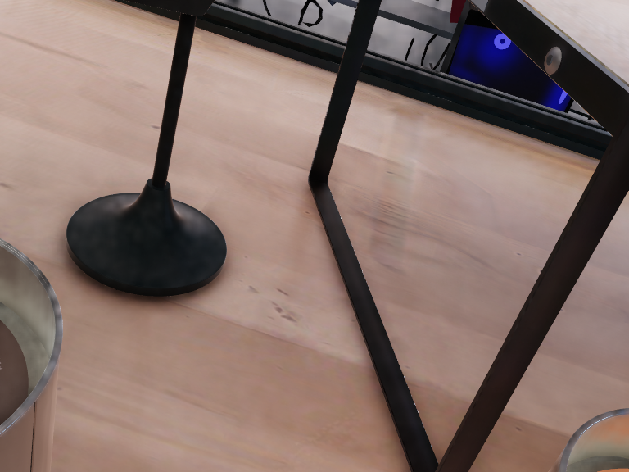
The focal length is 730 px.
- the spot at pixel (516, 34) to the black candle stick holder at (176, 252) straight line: 16.0 cm
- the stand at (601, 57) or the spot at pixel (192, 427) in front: the stand at (601, 57)
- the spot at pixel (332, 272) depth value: 33.5 cm
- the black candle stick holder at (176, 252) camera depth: 29.9 cm
